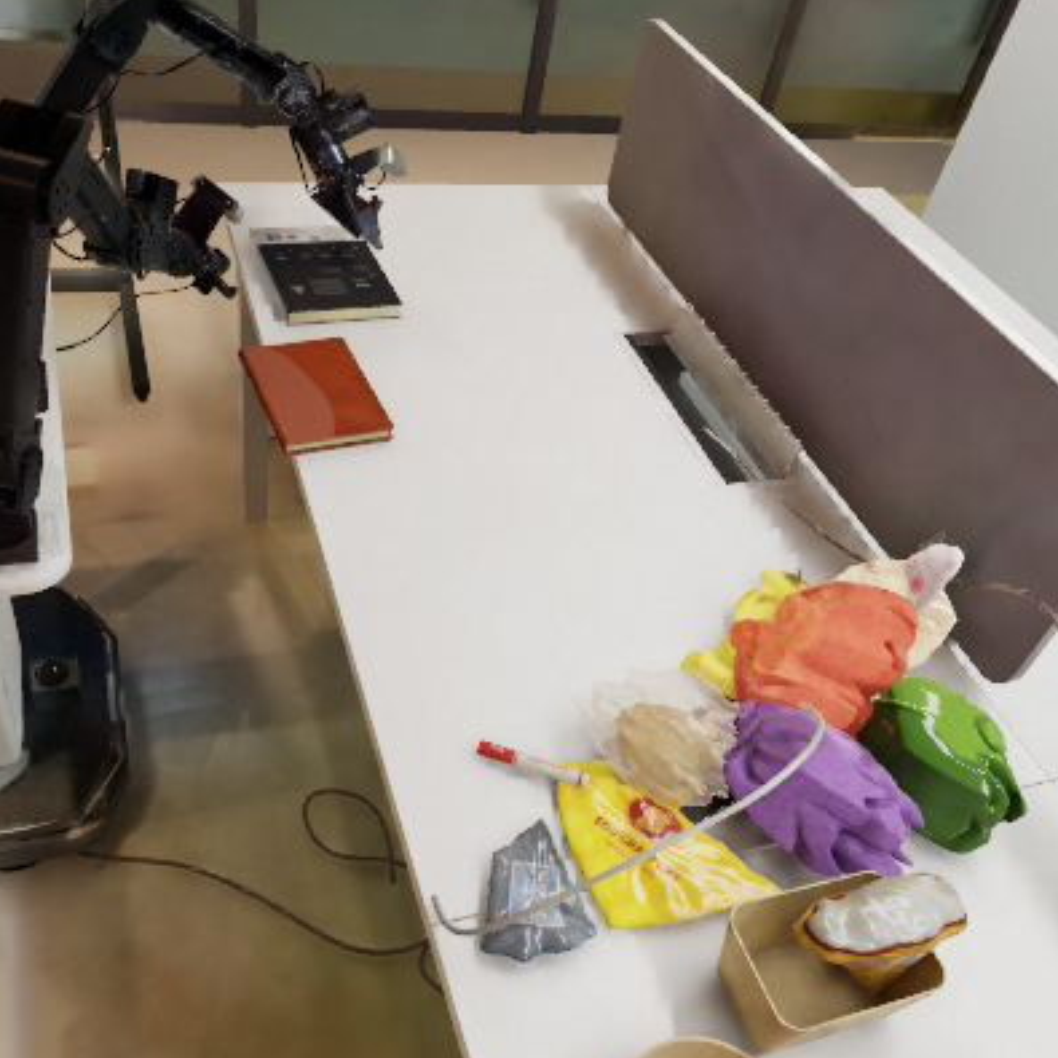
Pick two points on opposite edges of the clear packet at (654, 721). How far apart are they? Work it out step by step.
Physical span ≈ 12.3 cm
Edge pixels: (644, 792), (662, 669)
Span in pixels = √((662 − 644)² + (792 − 669)²) = 124 px
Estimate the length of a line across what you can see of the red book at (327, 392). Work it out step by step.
Physical span ≈ 15.2 cm
Edge pixels: (260, 403), (371, 386)
Span in pixels = √((371 − 260)² + (403 − 386)²) = 112 px
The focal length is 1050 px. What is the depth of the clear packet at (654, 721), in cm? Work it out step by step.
Depth = focal length × physical span ÷ span in pixels = 1050 × 12.3 ÷ 124 = 104.2 cm
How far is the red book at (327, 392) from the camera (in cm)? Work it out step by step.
Depth = focal length × physical span ÷ span in pixels = 1050 × 15.2 ÷ 112 = 142.5 cm
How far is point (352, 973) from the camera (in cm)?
162.9
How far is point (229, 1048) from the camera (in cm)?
152.2
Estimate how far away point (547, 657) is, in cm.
115.0
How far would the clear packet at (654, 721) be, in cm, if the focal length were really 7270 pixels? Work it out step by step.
Depth = focal length × physical span ÷ span in pixels = 7270 × 12.3 ÷ 124 = 721.1 cm
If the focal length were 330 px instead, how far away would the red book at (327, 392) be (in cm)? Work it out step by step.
Depth = focal length × physical span ÷ span in pixels = 330 × 15.2 ÷ 112 = 44.8 cm
